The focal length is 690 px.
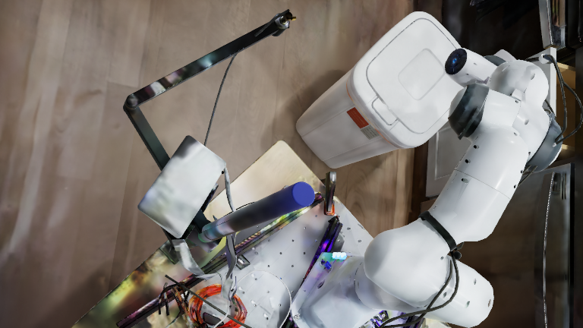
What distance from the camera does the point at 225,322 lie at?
57.74 inches

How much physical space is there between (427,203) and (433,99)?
1.835 ft

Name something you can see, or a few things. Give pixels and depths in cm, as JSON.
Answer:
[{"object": "white bin", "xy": [348, 142], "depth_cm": 227.7}, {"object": "white rectangular box", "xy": [182, 200], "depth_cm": 117.4}]

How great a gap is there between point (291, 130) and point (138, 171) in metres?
0.57

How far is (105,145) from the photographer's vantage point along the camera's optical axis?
2.27m

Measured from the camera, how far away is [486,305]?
4.005ft

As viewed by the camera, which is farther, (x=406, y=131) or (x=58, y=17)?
(x=58, y=17)

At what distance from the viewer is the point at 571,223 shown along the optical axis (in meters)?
1.83

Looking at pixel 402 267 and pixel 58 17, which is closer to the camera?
pixel 402 267

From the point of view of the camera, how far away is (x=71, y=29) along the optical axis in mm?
2307

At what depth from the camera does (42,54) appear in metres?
2.26

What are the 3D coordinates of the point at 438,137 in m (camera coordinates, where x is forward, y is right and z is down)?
(2.540, 0.539, -0.099)

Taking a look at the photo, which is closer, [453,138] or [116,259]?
[116,259]

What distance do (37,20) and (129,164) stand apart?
55.7 centimetres

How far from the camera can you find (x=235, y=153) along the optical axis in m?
2.43

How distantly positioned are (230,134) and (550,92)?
3.553ft

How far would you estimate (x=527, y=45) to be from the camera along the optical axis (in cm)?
208.4

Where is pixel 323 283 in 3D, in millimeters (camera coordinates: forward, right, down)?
(1474, 69, 255)
